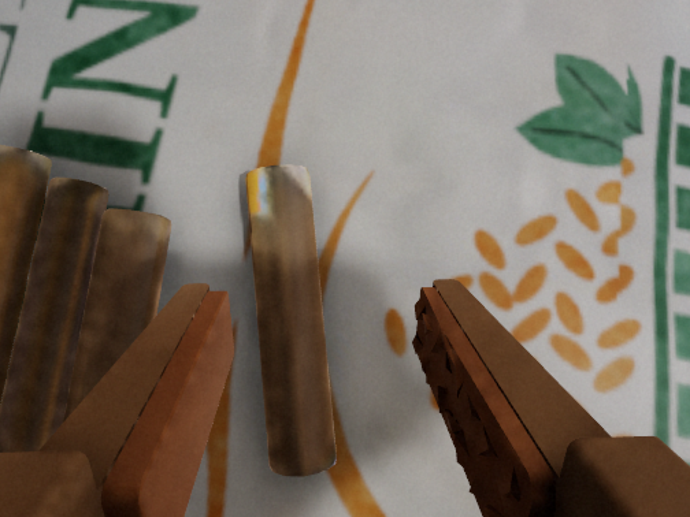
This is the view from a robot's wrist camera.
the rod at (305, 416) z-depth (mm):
97
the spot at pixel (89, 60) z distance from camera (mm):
105
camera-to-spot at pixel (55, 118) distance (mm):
105
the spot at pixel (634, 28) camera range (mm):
110
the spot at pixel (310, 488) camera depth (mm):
106
